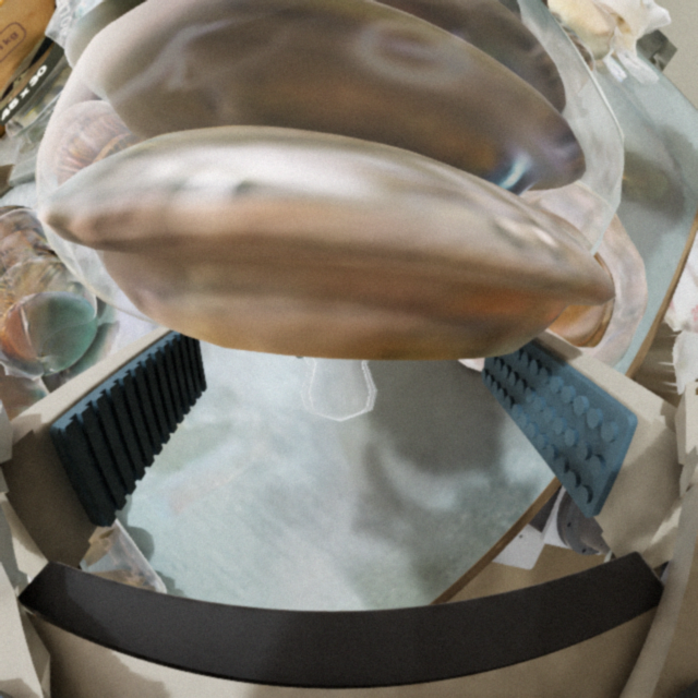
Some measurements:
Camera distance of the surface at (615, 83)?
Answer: ~33.7 cm
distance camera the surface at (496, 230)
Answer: ~2.5 cm
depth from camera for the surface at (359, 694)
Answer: ~1.2 cm
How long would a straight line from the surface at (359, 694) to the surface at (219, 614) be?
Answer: ~0.9 cm
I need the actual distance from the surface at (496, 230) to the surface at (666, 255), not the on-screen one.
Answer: ~47.3 cm
